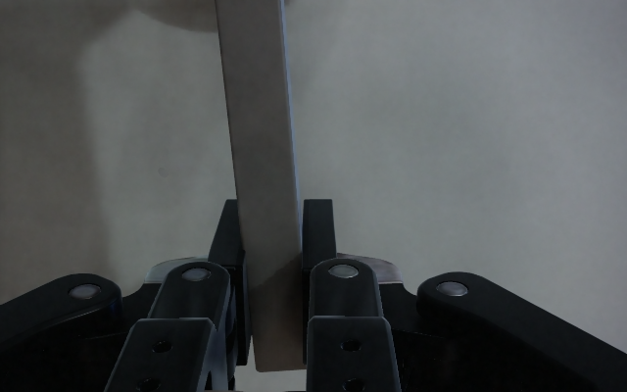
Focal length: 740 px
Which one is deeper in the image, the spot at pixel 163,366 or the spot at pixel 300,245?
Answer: spot at pixel 300,245
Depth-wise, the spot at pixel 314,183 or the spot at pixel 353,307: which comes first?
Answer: spot at pixel 353,307
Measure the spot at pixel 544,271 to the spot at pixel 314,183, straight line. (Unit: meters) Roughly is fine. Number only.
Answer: 0.07
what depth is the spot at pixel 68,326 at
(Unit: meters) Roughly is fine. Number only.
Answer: 0.12
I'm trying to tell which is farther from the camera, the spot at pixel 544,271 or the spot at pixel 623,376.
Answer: spot at pixel 544,271
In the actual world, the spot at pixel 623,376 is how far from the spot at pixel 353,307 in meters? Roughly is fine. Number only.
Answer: 0.04
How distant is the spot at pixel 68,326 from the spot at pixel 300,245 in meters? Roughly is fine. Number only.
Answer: 0.05
